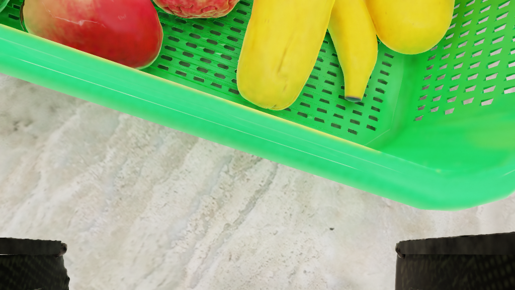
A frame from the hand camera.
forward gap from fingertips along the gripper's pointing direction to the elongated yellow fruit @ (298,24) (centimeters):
11.3
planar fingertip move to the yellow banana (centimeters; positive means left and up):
[-6.8, 8.7]
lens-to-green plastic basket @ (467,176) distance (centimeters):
15.0
